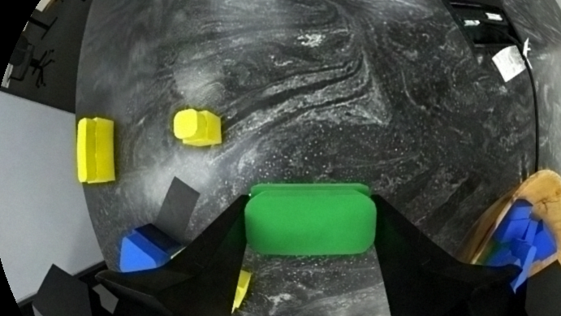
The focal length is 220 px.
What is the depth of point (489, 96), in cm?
23.3
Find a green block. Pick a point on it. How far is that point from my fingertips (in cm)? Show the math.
Where the fingertips would meet: pixel (308, 202), depth ≈ 11.1 cm
Green block: pixel (327, 209), depth ≈ 9.2 cm
Forward = object depth − fingertip depth = 9.2 − 11.1 = -1.9 cm
Right of the fingertips ≈ 0.8 cm
Down from the fingertips ≈ 0.0 cm
Distance = √(forward² + right² + down²) = √((-1.9)² + 0.8² + 0.0²) = 2.1 cm
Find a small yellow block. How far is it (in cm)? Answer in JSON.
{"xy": [209, 125], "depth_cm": 21.0}
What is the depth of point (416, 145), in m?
0.239
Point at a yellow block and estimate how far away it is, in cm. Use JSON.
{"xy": [95, 168], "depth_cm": 21.0}
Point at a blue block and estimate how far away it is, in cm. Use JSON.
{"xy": [540, 227], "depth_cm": 19.0}
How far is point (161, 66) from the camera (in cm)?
24.4
